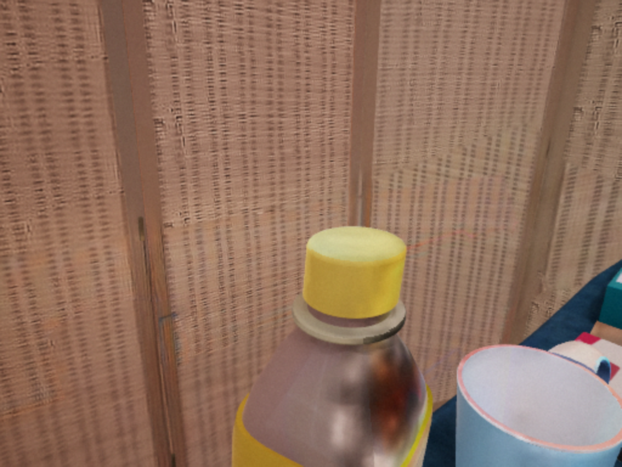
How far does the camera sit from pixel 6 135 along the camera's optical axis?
1.956 feet

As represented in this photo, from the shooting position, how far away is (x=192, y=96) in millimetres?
699

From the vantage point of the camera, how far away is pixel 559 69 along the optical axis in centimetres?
100.6

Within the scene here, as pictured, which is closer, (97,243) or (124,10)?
(124,10)

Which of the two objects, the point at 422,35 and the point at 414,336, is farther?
the point at 414,336

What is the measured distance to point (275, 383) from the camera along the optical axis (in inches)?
5.21

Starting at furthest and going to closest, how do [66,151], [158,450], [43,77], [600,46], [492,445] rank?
[600,46] > [158,450] > [66,151] > [43,77] > [492,445]

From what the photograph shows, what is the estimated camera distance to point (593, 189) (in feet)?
3.322

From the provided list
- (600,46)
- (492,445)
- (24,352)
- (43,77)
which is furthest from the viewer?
(600,46)

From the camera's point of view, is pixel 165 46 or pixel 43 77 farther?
pixel 165 46

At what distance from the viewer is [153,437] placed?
84.4 centimetres

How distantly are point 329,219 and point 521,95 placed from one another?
0.541 meters

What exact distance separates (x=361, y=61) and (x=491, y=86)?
1.068 feet

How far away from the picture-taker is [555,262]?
1.116 meters

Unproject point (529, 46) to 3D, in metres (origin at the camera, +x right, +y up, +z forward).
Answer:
(0.491, 0.420, 0.966)

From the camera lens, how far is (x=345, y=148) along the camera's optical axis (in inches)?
35.90

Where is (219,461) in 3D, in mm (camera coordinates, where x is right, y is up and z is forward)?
(-204, -507, 955)

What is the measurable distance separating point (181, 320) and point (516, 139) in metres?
0.871

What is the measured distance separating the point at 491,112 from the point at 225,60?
62.8 cm

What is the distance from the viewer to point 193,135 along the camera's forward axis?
28.28 inches

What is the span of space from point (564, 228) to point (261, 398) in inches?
45.45

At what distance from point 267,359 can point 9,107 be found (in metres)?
0.662

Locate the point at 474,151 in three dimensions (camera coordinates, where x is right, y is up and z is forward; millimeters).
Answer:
(388, 195, 1018)
